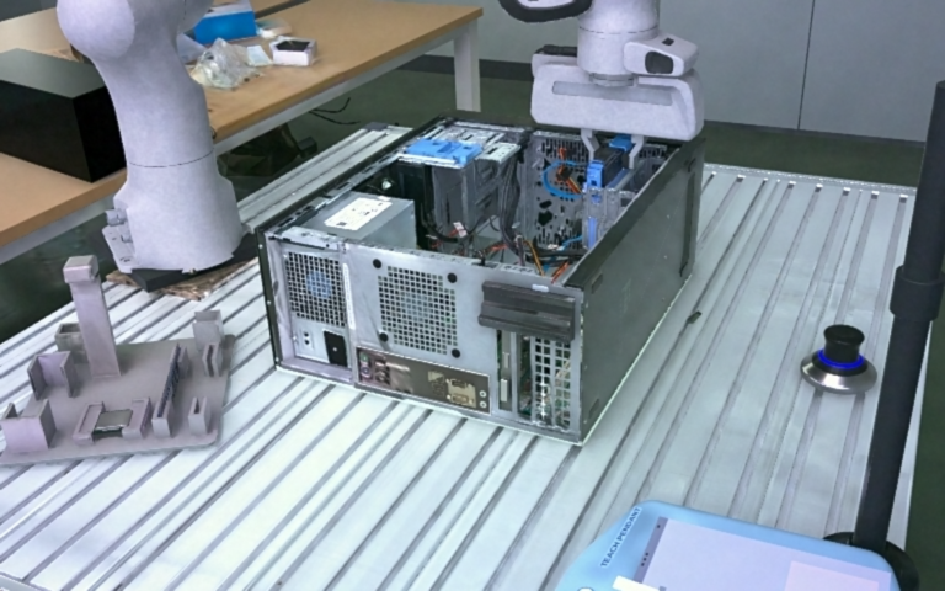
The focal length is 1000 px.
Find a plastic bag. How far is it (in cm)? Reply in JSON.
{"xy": [231, 63], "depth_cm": 233.2}
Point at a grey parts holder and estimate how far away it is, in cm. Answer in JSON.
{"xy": [111, 377], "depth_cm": 109.9}
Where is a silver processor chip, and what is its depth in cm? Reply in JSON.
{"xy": [107, 419], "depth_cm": 100.3}
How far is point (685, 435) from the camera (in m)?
0.976
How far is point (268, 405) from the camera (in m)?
1.055
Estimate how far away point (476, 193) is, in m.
1.250
